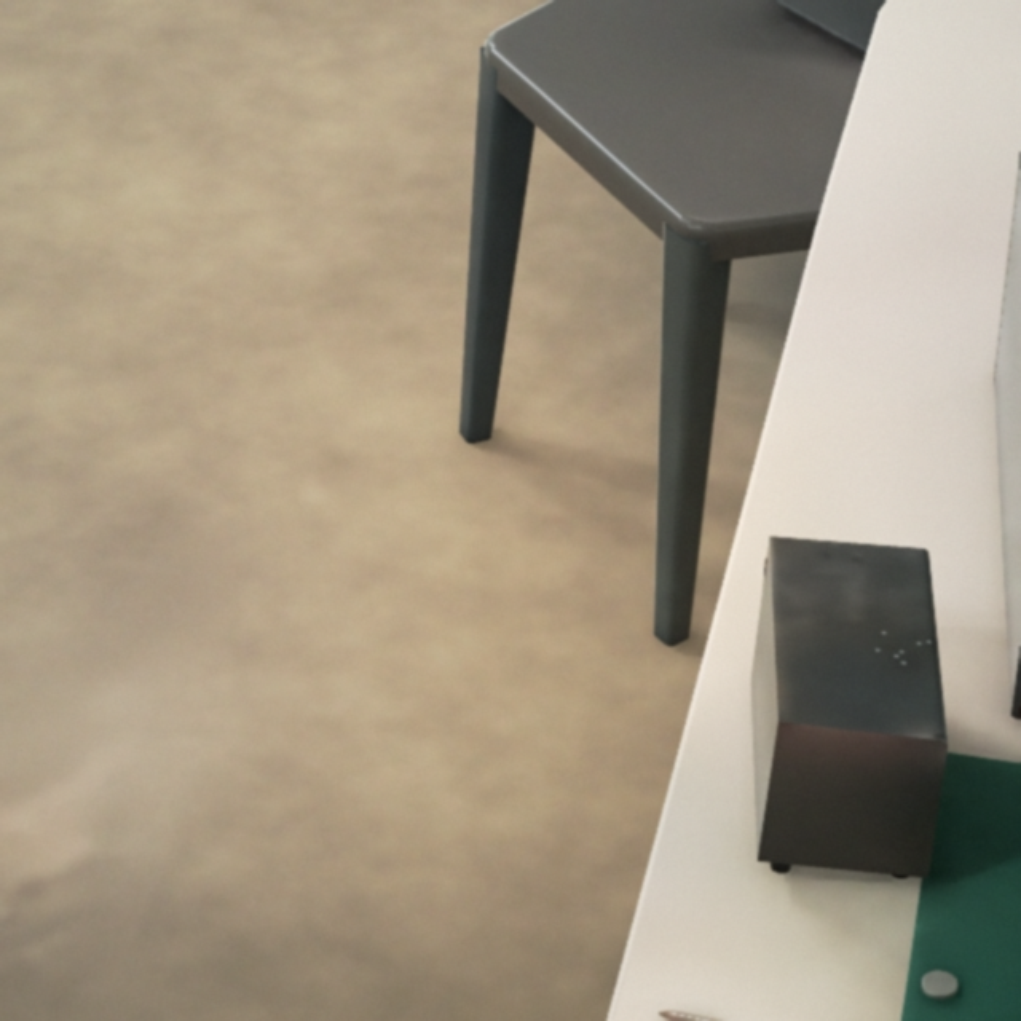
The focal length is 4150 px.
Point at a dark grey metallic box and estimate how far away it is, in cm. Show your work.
Position in the image: (875, 718)
Edge pixels: (849, 542), (849, 870)
Apparent size = 870 - 542 = 328 px
Real size ≈ 19.4 cm
Depth = focal length * real size / apparent size = 4150 * 19.4 / 328 = 245.5 cm
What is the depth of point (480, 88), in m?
3.65
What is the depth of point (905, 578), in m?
2.36
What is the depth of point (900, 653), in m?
2.30
